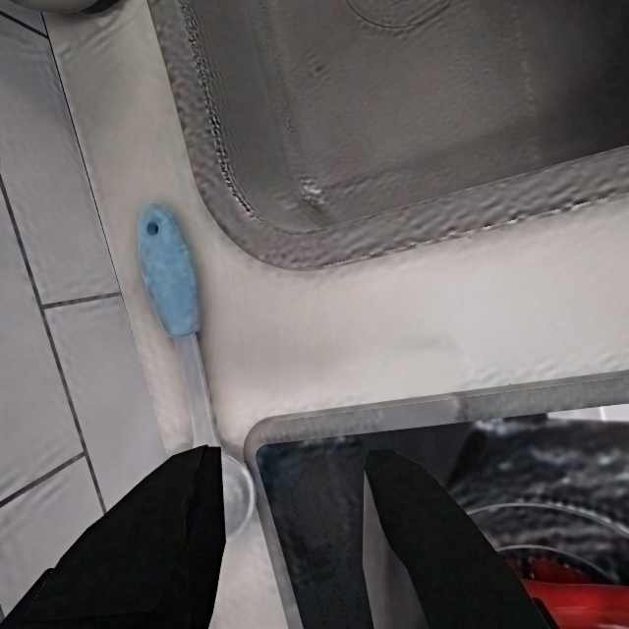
Which is nearer to the camera, would you say: the spot at (346, 590) or the spot at (427, 50)?
[A] the spot at (346, 590)
[B] the spot at (427, 50)
[A]
Give the depth of the spot at (75, 469) relative to the camera.
[A] 0.040 meters
[B] 0.135 meters
[C] 0.073 meters
[B]
How far from the camera would you say the kitchen utensil @ (170, 276) is?
[A] 0.223 meters
[B] 0.151 meters
[B]
What distance separates the spot at (94, 333) from the camera?
[A] 0.222 meters
[B] 0.325 meters
[C] 0.152 meters
[C]
Camera distance of the spot at (321, 196)?
[A] 0.207 meters
[B] 0.132 meters
[A]
What distance separates the spot at (312, 268) from the camera?
[A] 0.225 meters
[B] 0.141 meters
[B]
What's the distance to the spot at (222, 85) from the camera position?
[A] 0.153 meters
[B] 0.328 meters
[A]
How far is the spot at (94, 333) to the kitchen utensil @ (170, 276)?
[A] 0.035 meters
[B] 0.020 meters
[C] 0.061 meters
[D] 0.011 meters
[A]
